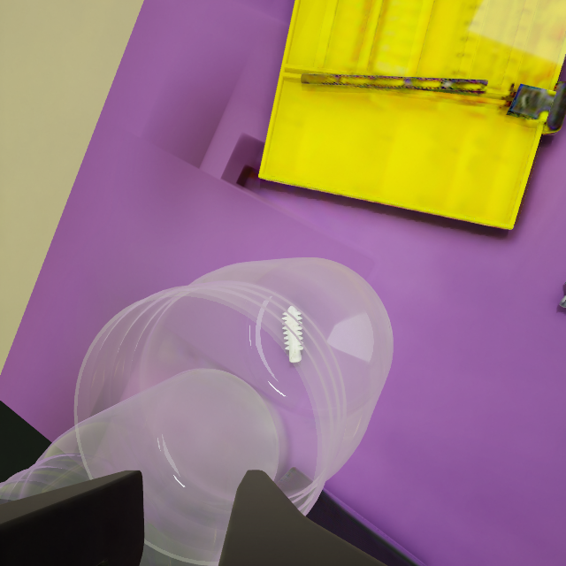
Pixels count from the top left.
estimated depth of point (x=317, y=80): 239 millimeters
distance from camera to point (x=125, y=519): 67 millimeters
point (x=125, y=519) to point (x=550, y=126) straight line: 234 millimeters
